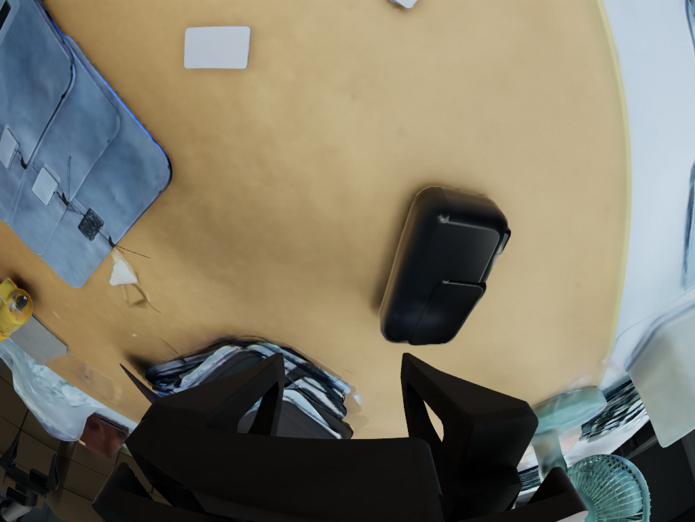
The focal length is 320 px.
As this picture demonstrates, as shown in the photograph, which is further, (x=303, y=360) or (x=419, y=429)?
(x=303, y=360)

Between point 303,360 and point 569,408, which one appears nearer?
point 303,360

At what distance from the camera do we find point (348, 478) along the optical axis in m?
0.051

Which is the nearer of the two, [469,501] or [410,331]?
[469,501]

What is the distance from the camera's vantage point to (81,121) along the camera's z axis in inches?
4.95

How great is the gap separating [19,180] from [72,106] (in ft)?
0.301

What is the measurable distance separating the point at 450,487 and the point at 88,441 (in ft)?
3.947

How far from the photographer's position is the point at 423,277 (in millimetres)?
170

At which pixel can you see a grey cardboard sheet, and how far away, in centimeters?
[28,340], 29.9 centimeters

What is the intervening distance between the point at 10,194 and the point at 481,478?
1.096 ft

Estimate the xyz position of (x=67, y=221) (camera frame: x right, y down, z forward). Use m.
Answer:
(-0.212, -0.030, 0.172)

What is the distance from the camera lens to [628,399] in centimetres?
37.7

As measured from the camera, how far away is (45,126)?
12.0 centimetres

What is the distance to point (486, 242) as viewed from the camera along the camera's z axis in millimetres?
155

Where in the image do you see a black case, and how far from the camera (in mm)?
(421, 295), 179 mm

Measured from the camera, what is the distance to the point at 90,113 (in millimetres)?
124

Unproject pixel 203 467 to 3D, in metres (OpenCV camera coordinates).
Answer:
(-0.030, 0.044, 0.052)

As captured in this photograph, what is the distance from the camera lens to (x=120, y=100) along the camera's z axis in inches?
4.89

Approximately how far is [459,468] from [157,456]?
0.241 feet
